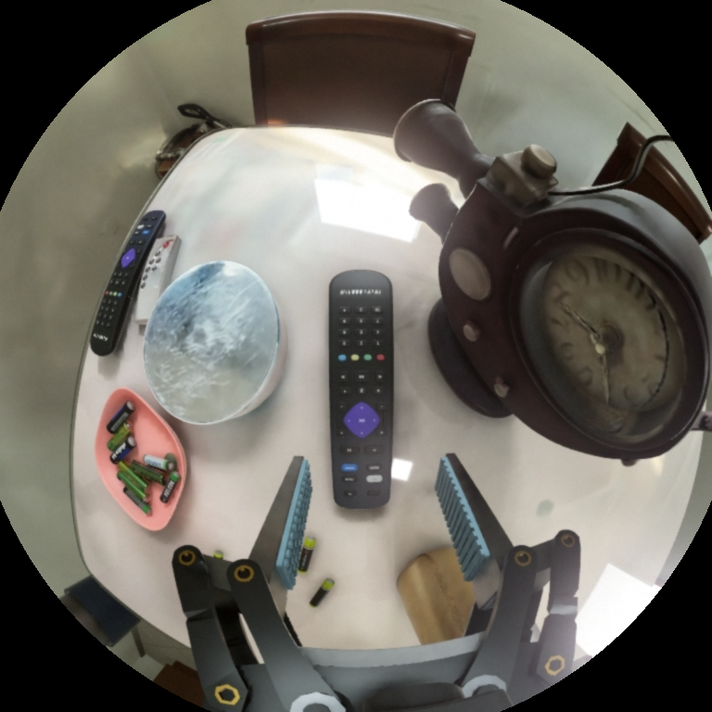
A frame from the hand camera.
Query: Quick check: how far is pixel (346, 503) from the black remote control at (370, 326) (centimeters)? Round it. Just the number.
Result: 15
Query: From the camera, how far is the black remote control at (370, 326) (centimeters)? Round it. Just the number.
Result: 21
Query: Measure pixel (429, 561) to pixel (553, 319), straight line. I need it in centimeters. Round it. Just the number.
Result: 22
